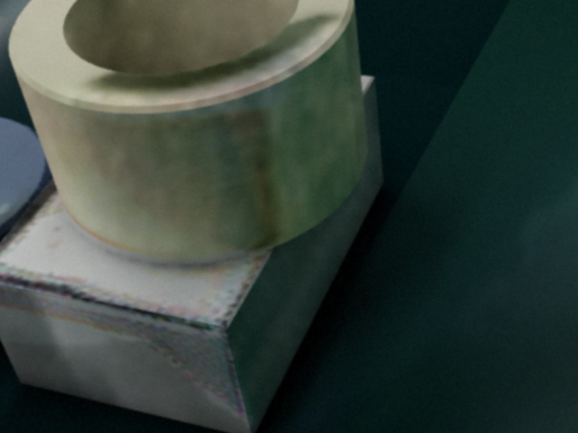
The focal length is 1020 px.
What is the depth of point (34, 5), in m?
0.33
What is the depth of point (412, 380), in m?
0.35
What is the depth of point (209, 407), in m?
0.33
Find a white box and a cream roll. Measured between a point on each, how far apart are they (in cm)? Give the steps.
White box: pixel (217, 364), depth ≈ 31.3 cm
Cream roll: pixel (240, 92), depth ≈ 28.3 cm
Offset across the image ≈ 8.0 cm
Depth offset = 31.3 - 28.3 = 3.0 cm
Distance = √(offset across the image² + depth offset²) = √(8.0² + 3.0²) = 8.5 cm
